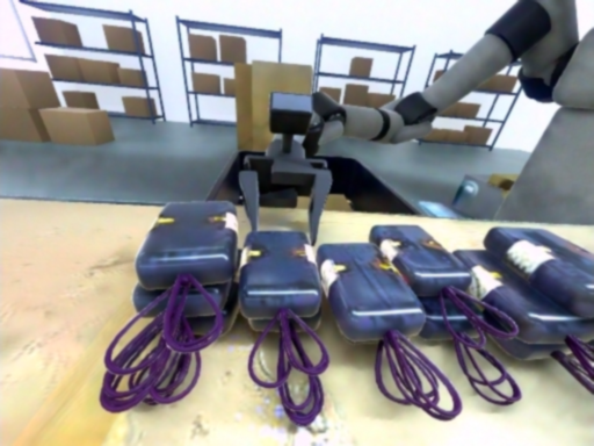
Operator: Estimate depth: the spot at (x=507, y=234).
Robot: 19.5 cm
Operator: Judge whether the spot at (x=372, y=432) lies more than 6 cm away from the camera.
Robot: yes
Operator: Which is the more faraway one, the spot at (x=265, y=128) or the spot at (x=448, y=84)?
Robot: the spot at (x=265, y=128)
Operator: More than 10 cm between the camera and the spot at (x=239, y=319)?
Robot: yes
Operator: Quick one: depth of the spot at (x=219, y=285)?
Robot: 15.3 cm
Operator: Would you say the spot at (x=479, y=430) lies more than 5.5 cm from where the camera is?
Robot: yes
